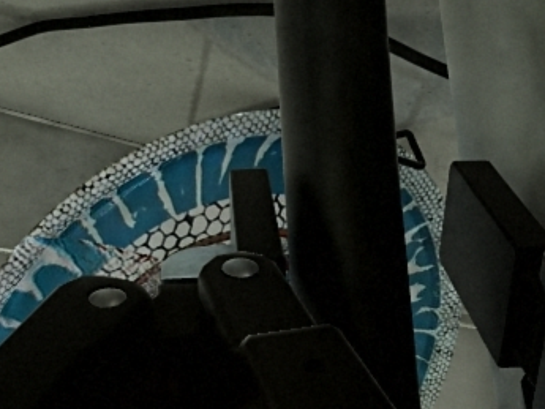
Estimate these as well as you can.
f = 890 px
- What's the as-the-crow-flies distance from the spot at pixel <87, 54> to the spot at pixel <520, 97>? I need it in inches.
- They're about 15.3 inches apart.
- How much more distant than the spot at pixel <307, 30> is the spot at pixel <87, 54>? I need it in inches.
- Approximately 14.3 inches.
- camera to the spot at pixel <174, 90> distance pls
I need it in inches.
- The camera is 22.7 inches from the spot at pixel <174, 90>.
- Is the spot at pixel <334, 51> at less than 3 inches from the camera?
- No.
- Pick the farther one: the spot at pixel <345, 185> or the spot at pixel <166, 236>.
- The spot at pixel <166, 236> is more distant.
